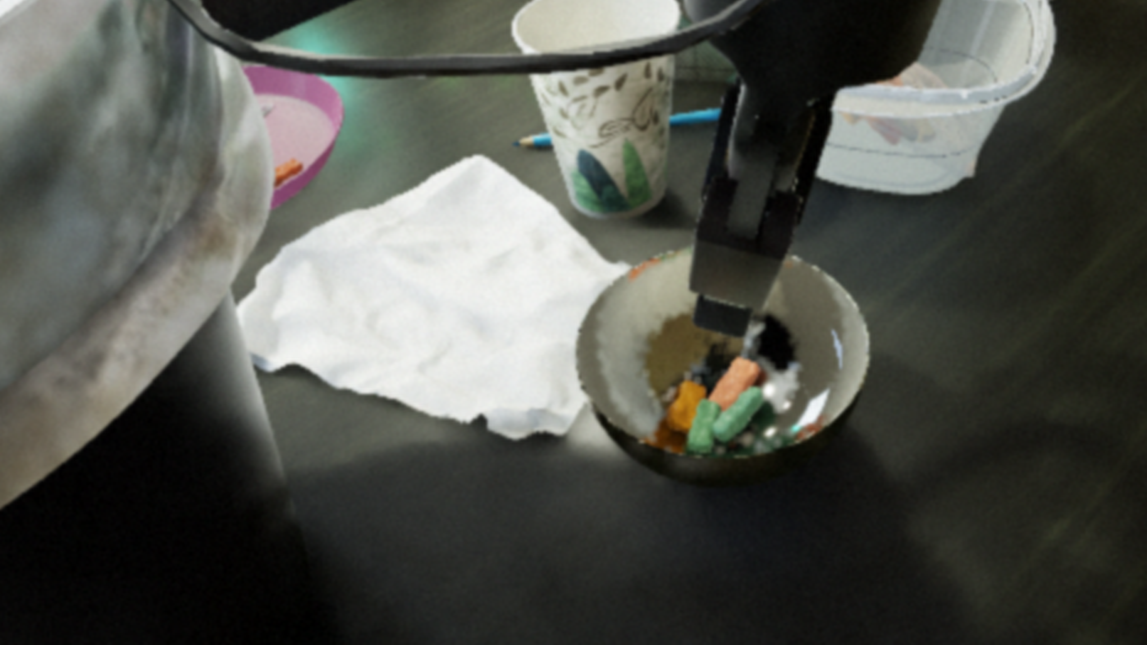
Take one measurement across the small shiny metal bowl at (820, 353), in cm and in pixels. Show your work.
Real size ≈ 12.5 cm
Opposite edges: (575, 368), (868, 368)
Size in the image = 868 - 575 = 293 px
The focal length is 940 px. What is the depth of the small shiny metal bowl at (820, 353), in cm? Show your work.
Depth = focal length × real size / size in the image = 940 × 12.5 / 293 = 40.1 cm
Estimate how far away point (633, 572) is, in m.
0.385
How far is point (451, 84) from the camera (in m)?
0.682
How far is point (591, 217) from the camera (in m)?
0.556
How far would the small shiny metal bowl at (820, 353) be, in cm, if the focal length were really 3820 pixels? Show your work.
Depth = focal length × real size / size in the image = 3820 × 12.5 / 293 = 163.0 cm
